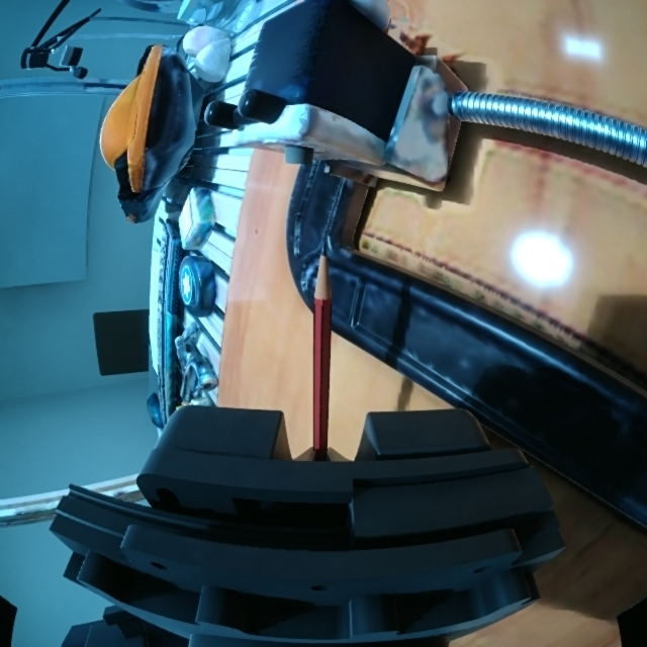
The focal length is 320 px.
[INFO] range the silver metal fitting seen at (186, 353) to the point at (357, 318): 32.1 cm
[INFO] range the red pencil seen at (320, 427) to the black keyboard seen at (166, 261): 40.3 cm
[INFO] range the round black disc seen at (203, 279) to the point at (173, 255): 11.0 cm
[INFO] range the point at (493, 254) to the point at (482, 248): 0.6 cm
